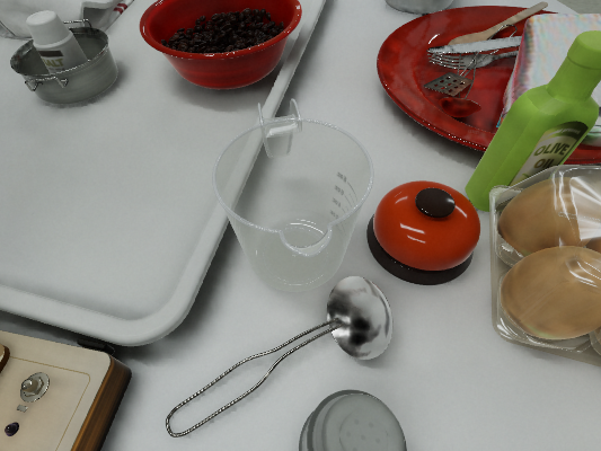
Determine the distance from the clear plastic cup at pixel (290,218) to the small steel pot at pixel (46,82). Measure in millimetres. Close to 286 millimetres.
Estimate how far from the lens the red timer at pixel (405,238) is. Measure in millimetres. Roughly 217 millimetres from the viewpoint.
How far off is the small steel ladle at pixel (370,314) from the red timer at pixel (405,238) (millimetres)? They're about 51 millimetres apart.
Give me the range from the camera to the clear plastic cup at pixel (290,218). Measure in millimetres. Close to 263 millimetres.
